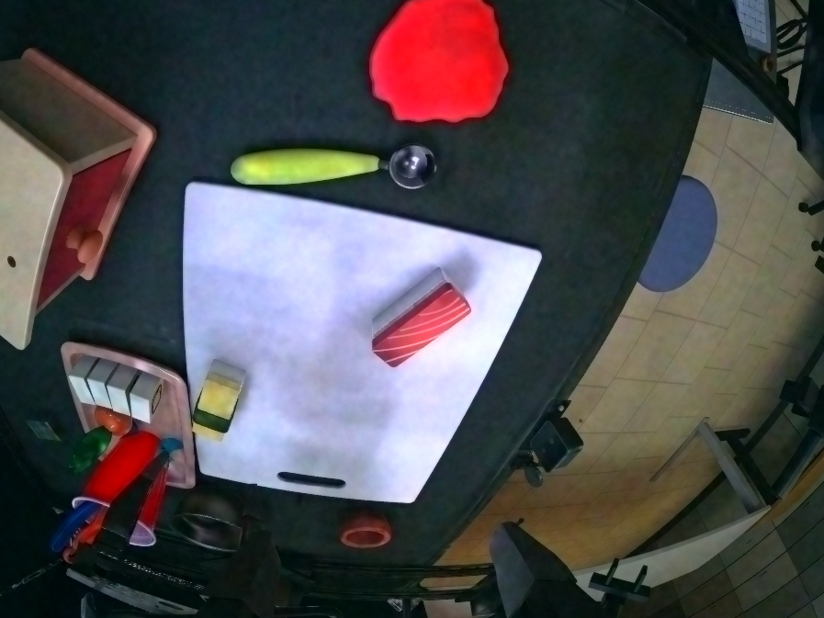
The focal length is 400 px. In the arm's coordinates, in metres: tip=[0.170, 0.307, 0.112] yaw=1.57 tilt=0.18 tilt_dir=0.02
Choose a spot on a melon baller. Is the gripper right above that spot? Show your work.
Melon baller: pixel (422, 162)
Where the gripper would land: (368, 254)
Gap right in the image ≈ 0.036 m
Gap up in the image ≈ 0.067 m
Image right, in the arm's axes = (cos(yaw), sin(yaw)) = (cos(1.57), sin(1.57)) = (0.001, 1.000)
Image up, in the arm's axes = (-sin(yaw), cos(yaw)) = (-1.000, 0.001)
Move = gap right * image right + gap up * image up = 0.036 * (0.001, 1.000) + 0.067 * (-1.000, 0.001) = (-0.067, 0.036) m
Goal = tip + move = (0.170, 0.307) + (-0.067, 0.036) = (0.103, 0.343) m
Length of the move = sqrt((-0.067)^2 + 0.036^2) = 0.076 m
Lined up (within 0.02 m)? 0.076 >= 0.02, so no
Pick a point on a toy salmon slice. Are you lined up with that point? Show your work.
Toy salmon slice: pixel (411, 331)
Where the gripper would land: (368, 254)
Gap right in the image ≈ 0.030 m
Gap up in the image ≈ -0.044 m
Image right, in the arm's axes = (cos(yaw), sin(yaw)) = (cos(1.57), sin(1.57)) = (0.001, 1.000)
Image up, in the arm's axes = (-sin(yaw), cos(yaw)) = (-1.000, 0.001)
Move = gap right * image right + gap up * image up = 0.030 * (0.001, 1.000) + (-0.044) * (-1.000, 0.001) = (0.044, 0.030) m
Goal = tip + move = (0.170, 0.307) + (0.044, 0.030) = (0.214, 0.337) m
Length of the move = sqrt(0.044^2 + 0.030^2) = 0.053 m
Lined up (within 0.02 m)? 0.053 >= 0.02, so no
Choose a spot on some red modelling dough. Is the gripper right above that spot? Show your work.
Red modelling dough: pixel (457, 50)
Where the gripper would land: (368, 254)
Gap right in the image ≈ 0.055 m
Gap up in the image ≈ 0.144 m
Image right, in the arm's axes = (cos(yaw), sin(yaw)) = (cos(1.57), sin(1.57)) = (0.001, 1.000)
Image up, in the arm's axes = (-sin(yaw), cos(yaw)) = (-1.000, 0.001)
Move = gap right * image right + gap up * image up = 0.055 * (0.001, 1.000) + 0.144 * (-1.000, 0.001) = (-0.144, 0.055) m
Goal = tip + move = (0.170, 0.307) + (-0.144, 0.055) = (0.026, 0.362) m
Length of the move = sqrt((-0.144)^2 + 0.055^2) = 0.154 m
Lined up (within 0.02 m)? 0.154 >= 0.02, so no
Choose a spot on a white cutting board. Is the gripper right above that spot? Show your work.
White cutting board: pixel (345, 407)
Where the gripper would land: (368, 254)
Gap right in the image ≈ -0.019 m
Gap up in the image ≈ -0.158 m
Image right, in the arm's axes = (cos(yaw), sin(yaw)) = (cos(1.57), sin(1.57)) = (0.001, 1.000)
Image up, in the arm's axes = (-sin(yaw), cos(yaw)) = (-1.000, 0.001)
Move = gap right * image right + gap up * image up = -0.019 * (0.001, 1.000) + (-0.158) * (-1.000, 0.001) = (0.158, -0.019) m
Goal = tip + move = (0.170, 0.307) + (0.158, -0.019) = (0.328, 0.288) m
Length of the move = sqrt(0.158^2 + (-0.019)^2) = 0.159 m
Lined up (within 0.02 m)? 0.159 >= 0.02, so no
